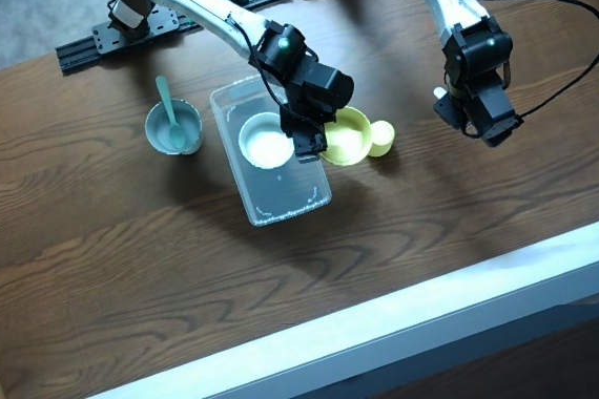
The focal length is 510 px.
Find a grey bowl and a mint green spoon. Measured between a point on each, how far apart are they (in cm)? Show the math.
Grey bowl: at (180, 107), depth ≈ 111.8 cm
Mint green spoon: at (176, 129), depth ≈ 111.0 cm
Difference across the image ≈ 5.0 cm
Depth difference = 111.8 - 111.0 = 0.8 cm
Straight-line distance = √(difference across the image² + depth difference²) = √(5.0² + 0.8²) = 5.1 cm
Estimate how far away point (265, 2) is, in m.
1.228
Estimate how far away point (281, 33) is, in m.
0.797
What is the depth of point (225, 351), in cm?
115.3
